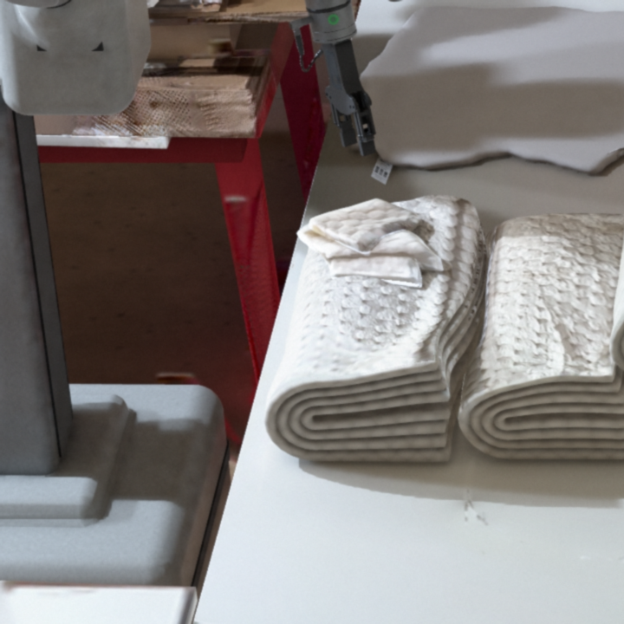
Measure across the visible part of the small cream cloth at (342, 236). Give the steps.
True span ≈ 17.2 cm
Edges: (297, 232), (427, 246)
Span in the image = √((427 − 297)² + (246 − 232)²) = 131 px
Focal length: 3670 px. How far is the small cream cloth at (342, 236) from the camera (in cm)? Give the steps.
Depth = focal length × true span ÷ span in the image = 3670 × 17.2 ÷ 131 = 481.9 cm
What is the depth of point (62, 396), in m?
5.421
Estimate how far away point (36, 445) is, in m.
5.358
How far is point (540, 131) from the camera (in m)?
5.072
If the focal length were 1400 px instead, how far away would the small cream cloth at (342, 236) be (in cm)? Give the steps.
Depth = focal length × true span ÷ span in the image = 1400 × 17.2 ÷ 131 = 183.8 cm
